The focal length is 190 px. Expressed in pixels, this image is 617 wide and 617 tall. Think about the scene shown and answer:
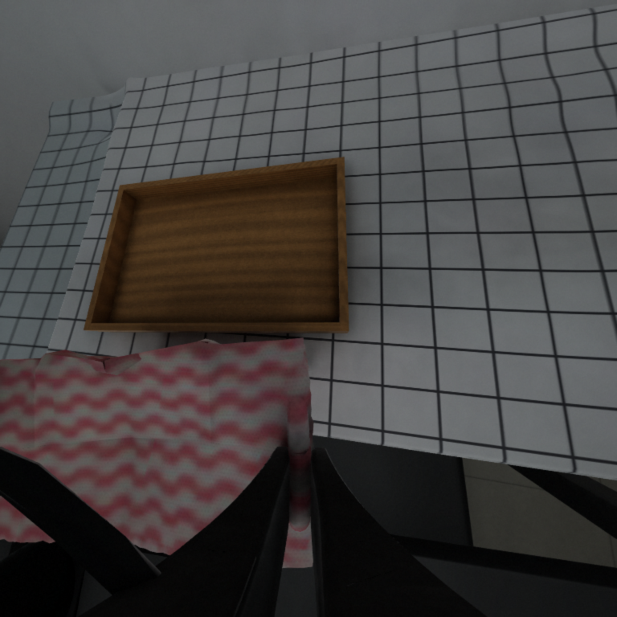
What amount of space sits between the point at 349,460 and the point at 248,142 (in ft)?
2.68

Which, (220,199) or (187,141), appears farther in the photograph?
(187,141)

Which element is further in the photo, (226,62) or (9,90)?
(9,90)

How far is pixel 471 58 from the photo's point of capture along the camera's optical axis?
24.2 cm

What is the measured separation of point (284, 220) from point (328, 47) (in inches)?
11.43

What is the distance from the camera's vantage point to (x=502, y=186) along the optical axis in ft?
0.67

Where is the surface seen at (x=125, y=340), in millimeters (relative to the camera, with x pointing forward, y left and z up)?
(232, 221, -38)

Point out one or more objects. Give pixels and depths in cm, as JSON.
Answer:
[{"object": "wooden tray wall", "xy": [118, 234], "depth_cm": 24.2}]

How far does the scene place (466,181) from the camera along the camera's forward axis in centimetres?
21.0

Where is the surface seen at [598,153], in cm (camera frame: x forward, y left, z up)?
(19.5, -29.5, 15.8)

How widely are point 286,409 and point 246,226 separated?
21.3 cm

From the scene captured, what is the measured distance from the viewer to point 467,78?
9.30 inches

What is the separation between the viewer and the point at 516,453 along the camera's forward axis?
0.514 ft

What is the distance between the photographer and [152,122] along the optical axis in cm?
30.5

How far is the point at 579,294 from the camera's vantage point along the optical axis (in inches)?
6.83

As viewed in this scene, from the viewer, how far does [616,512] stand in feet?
0.76

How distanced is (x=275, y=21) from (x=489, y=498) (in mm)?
1413

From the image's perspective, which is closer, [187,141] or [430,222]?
[430,222]
